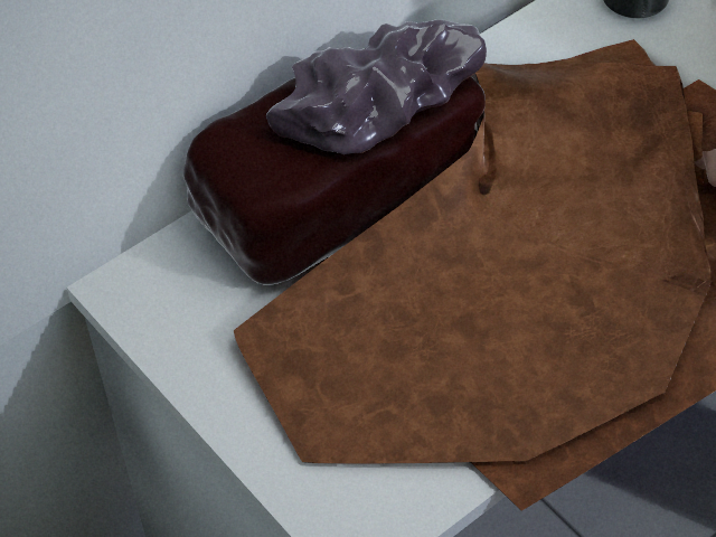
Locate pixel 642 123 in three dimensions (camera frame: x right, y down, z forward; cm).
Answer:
(33.9, -17.3, 185.6)

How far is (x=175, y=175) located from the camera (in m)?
1.762

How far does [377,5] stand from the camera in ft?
5.953

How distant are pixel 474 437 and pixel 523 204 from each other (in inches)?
12.03

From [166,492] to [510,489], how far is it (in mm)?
559

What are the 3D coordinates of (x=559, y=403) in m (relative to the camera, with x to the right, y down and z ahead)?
(0.209, 0.140, 1.616)

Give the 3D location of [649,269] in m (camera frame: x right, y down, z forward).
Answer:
(0.318, 0.001, 1.702)

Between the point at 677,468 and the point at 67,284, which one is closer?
the point at 67,284

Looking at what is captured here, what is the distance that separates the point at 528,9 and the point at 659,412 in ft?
2.095

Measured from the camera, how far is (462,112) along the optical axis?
5.704 feet

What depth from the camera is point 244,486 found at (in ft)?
5.227

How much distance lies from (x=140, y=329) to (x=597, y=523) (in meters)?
0.948

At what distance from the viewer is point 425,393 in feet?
5.368

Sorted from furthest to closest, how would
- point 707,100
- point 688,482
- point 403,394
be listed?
1. point 688,482
2. point 707,100
3. point 403,394

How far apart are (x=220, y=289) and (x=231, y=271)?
0.089 feet

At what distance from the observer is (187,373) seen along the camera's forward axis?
66.06 inches

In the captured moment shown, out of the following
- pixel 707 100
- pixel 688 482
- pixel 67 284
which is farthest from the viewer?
pixel 688 482

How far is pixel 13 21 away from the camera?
4.791 feet

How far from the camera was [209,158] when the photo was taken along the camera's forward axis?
169.3 centimetres

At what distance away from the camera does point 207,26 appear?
164.3 centimetres

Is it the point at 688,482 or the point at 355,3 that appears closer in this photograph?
the point at 355,3

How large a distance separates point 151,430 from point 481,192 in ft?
1.574
